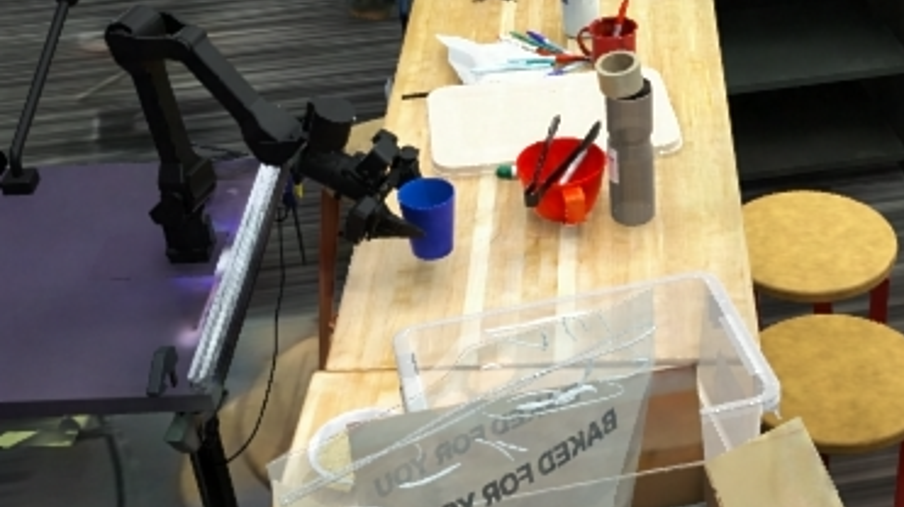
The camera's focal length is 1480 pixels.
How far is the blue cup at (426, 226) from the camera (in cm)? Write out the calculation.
True size ~ 11.9 cm
Edge pixels: (426, 177), (426, 260)
Apparent size = 260 - 177 = 83 px
Depth = focal length * true size / apparent size = 1480 * 11.9 / 83 = 212.2 cm
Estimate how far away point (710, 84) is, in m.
2.616
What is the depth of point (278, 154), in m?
2.088
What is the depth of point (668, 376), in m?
1.616
